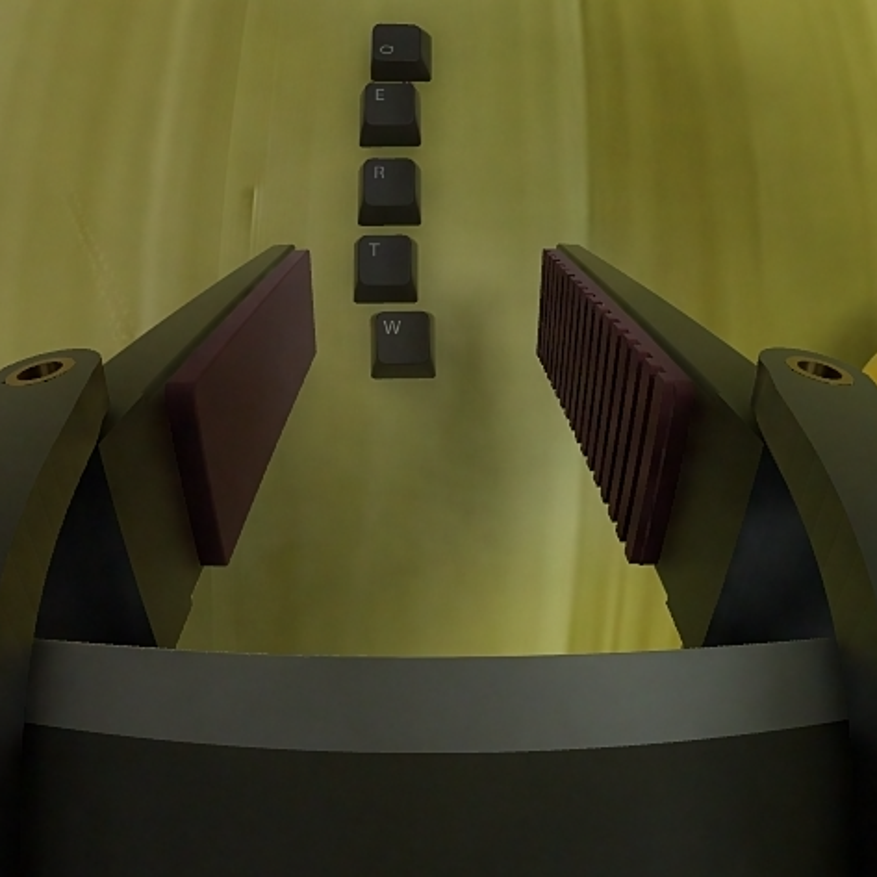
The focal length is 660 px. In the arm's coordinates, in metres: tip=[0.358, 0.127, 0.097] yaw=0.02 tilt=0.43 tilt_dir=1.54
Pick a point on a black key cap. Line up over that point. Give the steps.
Black key cap: pixel (395, 349)
Spot straight below the gripper: (420, 332)
Offset right in the image ≈ -0.007 m
Offset up in the image ≈ -0.004 m
Image right, in the arm's axes = (cos(yaw), sin(yaw)) = (cos(0.02), sin(0.02)) = (1.000, 0.020)
Image up, in the arm's axes = (-sin(yaw), cos(yaw)) = (-0.020, 1.000)
Move = offset right * image right + offset up * image up = -0.007 * (1.000, 0.020) + (-0.004) * (-0.020, 1.000) = (-0.007, -0.004) m
Goal = tip + move = (0.358, 0.127) + (-0.007, -0.004) = (0.351, 0.123) m
Length of the move = sqrt((-0.007)^2 + (-0.004)^2) = 0.008 m
Lined up to begin with (within 0.02 m)? 0.008 < 0.02, so yes
